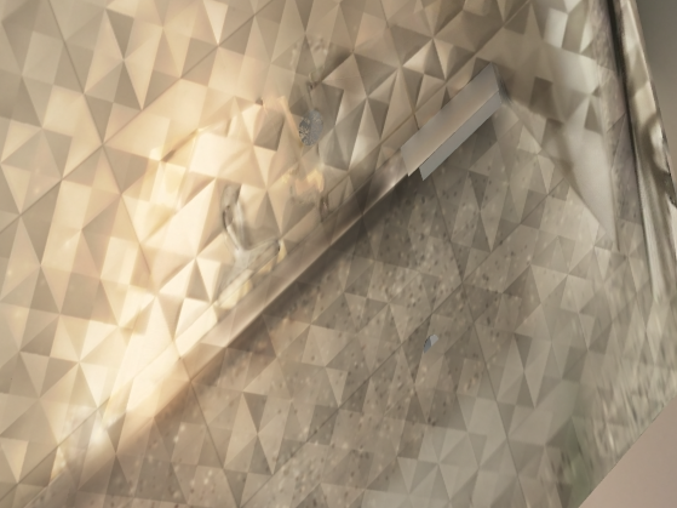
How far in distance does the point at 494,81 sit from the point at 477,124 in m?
0.075

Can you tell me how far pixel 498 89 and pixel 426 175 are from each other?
8.24 inches

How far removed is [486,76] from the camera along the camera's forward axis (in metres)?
4.198

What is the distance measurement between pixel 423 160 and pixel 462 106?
11.9 cm

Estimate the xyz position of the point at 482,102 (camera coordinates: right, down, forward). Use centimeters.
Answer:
(23.1, -24.2, 420.4)

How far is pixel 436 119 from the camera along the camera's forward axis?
4121mm

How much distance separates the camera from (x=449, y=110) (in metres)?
4.142

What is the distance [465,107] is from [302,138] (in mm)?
393

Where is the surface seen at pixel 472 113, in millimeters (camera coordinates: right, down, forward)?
(214, -224, 4190)

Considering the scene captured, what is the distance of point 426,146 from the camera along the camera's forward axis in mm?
4115

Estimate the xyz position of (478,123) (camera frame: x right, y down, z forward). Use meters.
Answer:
(0.225, -0.210, 4.207)

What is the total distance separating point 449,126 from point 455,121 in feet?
0.053

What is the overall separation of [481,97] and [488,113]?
3.6cm

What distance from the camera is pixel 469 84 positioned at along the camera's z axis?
4167 millimetres

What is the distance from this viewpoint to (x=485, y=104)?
13.813ft

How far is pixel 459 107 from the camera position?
4160 mm

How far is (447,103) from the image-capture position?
4.134m

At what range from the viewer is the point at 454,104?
4149mm
